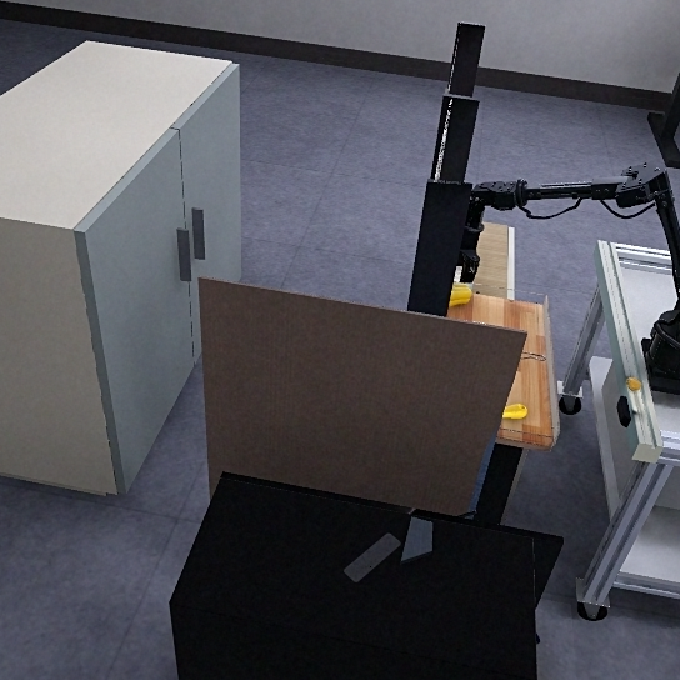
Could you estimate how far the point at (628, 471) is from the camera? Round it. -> 1.5 m.
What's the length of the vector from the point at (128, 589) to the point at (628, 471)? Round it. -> 1.1 m.
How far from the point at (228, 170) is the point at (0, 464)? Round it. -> 0.9 m.
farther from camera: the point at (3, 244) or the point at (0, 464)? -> The point at (0, 464).
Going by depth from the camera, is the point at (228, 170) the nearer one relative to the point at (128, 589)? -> No.
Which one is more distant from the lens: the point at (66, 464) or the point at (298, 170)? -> The point at (298, 170).
